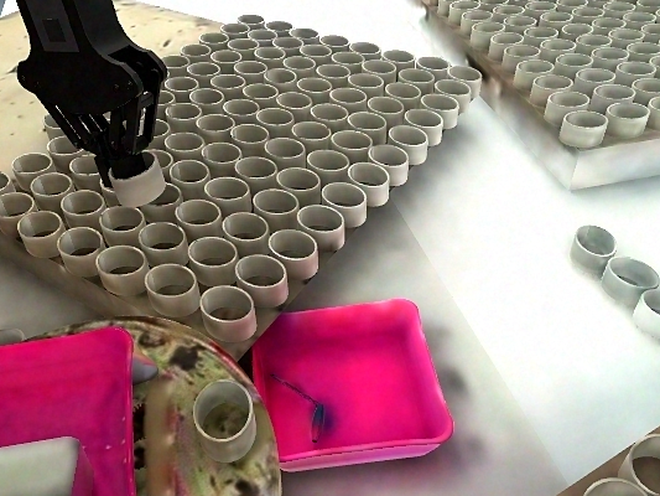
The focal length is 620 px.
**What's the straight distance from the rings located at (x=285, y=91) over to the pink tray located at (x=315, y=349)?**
10.8 inches

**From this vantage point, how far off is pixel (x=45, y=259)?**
16.7 inches

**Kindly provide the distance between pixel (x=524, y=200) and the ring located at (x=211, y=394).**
12.8 inches

